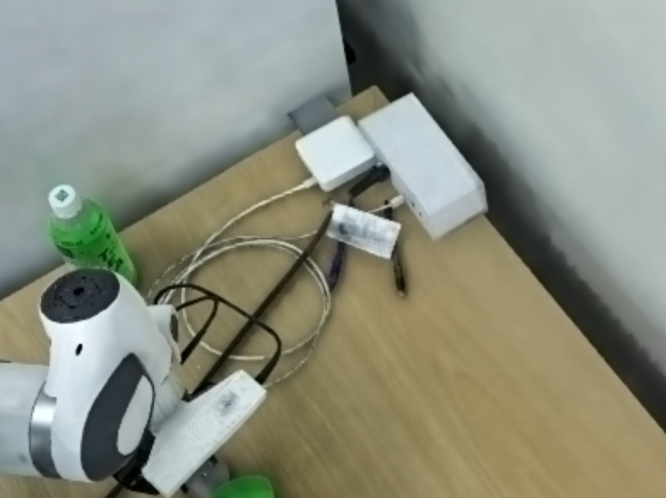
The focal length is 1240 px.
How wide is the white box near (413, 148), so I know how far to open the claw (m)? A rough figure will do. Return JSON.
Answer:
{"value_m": 0.1}
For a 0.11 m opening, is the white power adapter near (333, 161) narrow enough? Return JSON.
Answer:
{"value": true}
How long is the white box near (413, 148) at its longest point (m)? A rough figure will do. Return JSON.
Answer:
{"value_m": 0.2}
